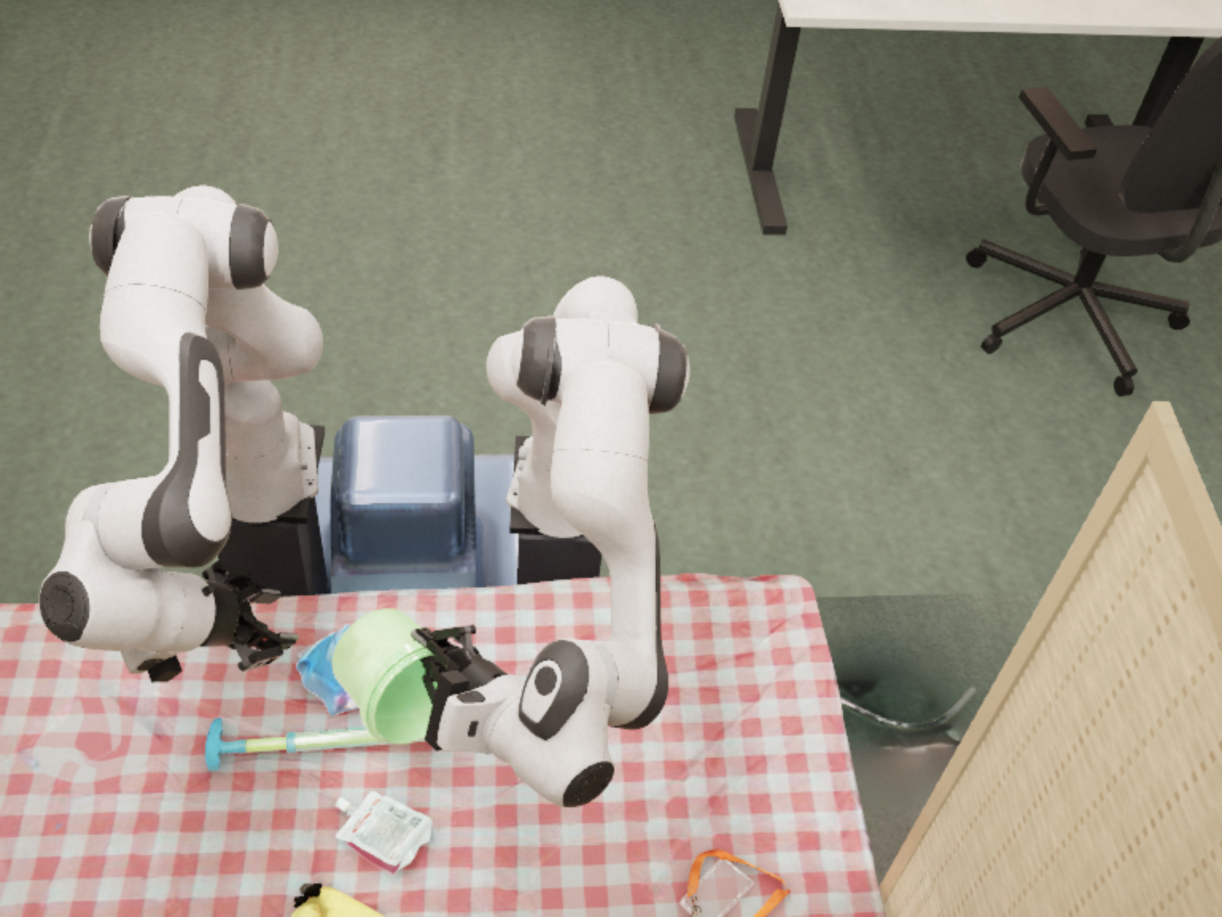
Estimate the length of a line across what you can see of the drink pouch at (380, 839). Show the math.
True size ~ 8.7 cm
Opposite edges: (369, 862), (399, 802)
Size in the image = sqrt((399 - 369)**2 + (862 - 802)**2) = 67 px
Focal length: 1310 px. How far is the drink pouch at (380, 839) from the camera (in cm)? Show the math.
Depth = focal length * true size / size in the image = 1310 * 8.7 / 67 = 170.1 cm
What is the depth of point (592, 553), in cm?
217.7
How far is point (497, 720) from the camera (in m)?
1.50
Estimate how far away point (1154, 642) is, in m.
1.10
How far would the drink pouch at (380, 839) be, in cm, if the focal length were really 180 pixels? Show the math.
Depth = focal length * true size / size in the image = 180 * 8.7 / 67 = 23.4 cm
